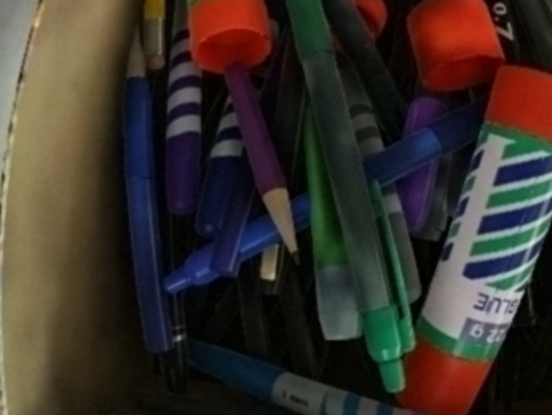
- how far past the orange cap at <465, 45> is the point at <300, 366>, depth-wise
(in mm)
- Roughly 49 mm.
- Need depth of the point at <457, 146> from the camera. (in mm)
- Roughly 122 mm.
- Range to the ballpoint pen at <315, 27>? (in mm)
- Roughly 124 mm.
- What distance is there between the point at <372, 93> and the ballpoint pen at <315, 27>? (in mm)
- Roughly 33 mm.
- How far away does the point at <372, 93> sit from the point where this was shot? (in mm)
- Roughly 145 mm.
